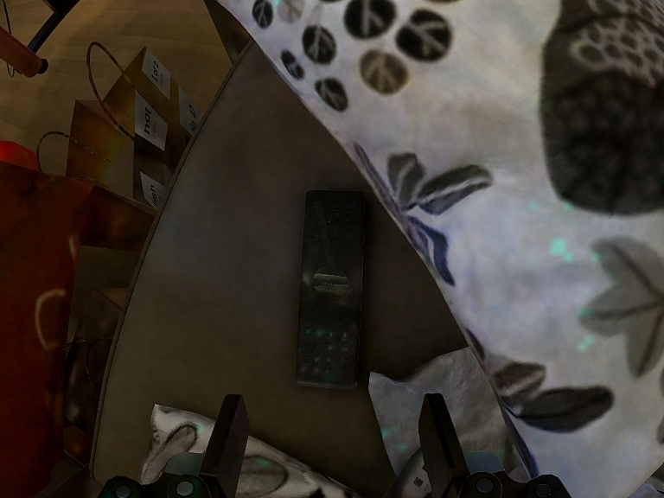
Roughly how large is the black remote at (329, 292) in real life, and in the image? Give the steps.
Real size ≈ 16.7 cm
Opposite edges: (325, 387), (335, 190)
Size in pixels = √((335 − 325)² + (387 − 190)²) = 197 px
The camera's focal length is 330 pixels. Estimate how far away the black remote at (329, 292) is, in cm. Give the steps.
Depth = focal length × real size / size in pixels = 330 × 16.7 / 197 = 28.0 cm
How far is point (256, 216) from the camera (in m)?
0.305
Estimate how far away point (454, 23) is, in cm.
8.6
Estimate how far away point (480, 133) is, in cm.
10.2
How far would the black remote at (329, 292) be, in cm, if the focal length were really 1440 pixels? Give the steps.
Depth = focal length × real size / size in pixels = 1440 × 16.7 / 197 = 122.1 cm
